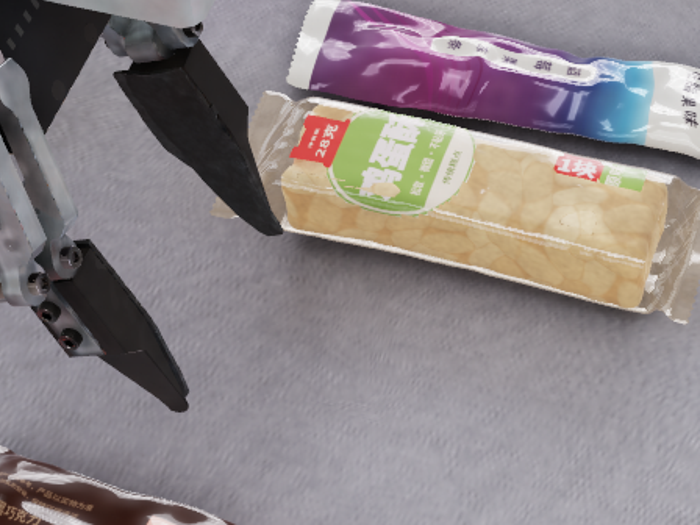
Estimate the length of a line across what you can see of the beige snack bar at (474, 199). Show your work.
True span ≈ 4.1 cm
Opposite edges: (459, 267), (490, 134)
Span in pixels = √((490 - 459)² + (267 - 134)²) = 137 px
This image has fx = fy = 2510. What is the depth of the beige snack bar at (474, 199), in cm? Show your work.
Depth = focal length × true span / span in pixels = 2510 × 4.1 / 137 = 75.1 cm
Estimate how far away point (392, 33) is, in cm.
80.7
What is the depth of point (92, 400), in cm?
73.5
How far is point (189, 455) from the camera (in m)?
0.722
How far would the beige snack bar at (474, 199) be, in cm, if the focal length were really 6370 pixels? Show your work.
Depth = focal length × true span / span in pixels = 6370 × 4.1 / 137 = 190.6 cm
